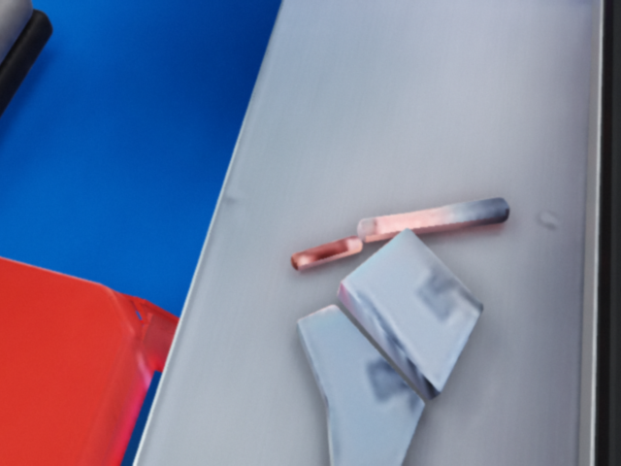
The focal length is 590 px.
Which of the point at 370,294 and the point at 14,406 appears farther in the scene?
the point at 14,406

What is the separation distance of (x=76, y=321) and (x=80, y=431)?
4.07 inches

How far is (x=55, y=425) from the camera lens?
20.85 inches

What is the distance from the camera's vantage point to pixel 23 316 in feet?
1.869

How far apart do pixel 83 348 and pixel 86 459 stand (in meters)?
0.101

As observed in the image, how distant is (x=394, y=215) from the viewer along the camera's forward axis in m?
0.299

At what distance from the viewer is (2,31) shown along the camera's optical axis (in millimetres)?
1151

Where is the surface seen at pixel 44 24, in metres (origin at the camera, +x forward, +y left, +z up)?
(1.262, 0.576, 0.450)

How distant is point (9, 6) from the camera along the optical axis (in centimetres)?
116.3

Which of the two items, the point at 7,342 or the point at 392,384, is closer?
the point at 392,384

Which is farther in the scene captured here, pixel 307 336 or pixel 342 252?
pixel 342 252

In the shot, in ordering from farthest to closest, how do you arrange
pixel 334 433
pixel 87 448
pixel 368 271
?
1. pixel 87 448
2. pixel 368 271
3. pixel 334 433

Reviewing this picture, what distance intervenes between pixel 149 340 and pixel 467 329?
17.27 inches

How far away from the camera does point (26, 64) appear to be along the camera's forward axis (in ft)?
4.062

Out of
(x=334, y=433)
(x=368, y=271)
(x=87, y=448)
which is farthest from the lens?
(x=87, y=448)

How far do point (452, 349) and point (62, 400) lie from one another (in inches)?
16.42

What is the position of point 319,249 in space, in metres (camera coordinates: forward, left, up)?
(0.289, -0.005, -0.008)

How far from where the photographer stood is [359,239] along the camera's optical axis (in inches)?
11.52

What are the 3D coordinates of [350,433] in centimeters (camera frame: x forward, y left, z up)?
(25.0, -1.7, -8.5)

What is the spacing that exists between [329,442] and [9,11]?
3.988ft

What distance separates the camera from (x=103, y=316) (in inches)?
22.56

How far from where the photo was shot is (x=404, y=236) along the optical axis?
11.01 inches

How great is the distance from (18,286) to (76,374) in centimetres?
11.1
